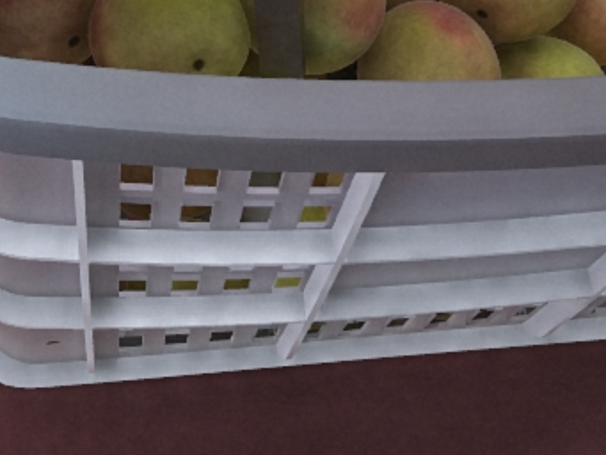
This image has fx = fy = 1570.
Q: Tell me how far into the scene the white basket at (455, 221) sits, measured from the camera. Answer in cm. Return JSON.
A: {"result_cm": 46}
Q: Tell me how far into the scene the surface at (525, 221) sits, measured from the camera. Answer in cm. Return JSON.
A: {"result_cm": 47}
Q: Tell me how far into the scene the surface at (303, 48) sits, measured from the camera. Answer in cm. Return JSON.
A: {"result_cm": 55}
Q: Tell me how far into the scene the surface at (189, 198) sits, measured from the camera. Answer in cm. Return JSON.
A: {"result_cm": 42}
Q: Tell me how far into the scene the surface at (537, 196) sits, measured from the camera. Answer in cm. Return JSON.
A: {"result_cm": 45}
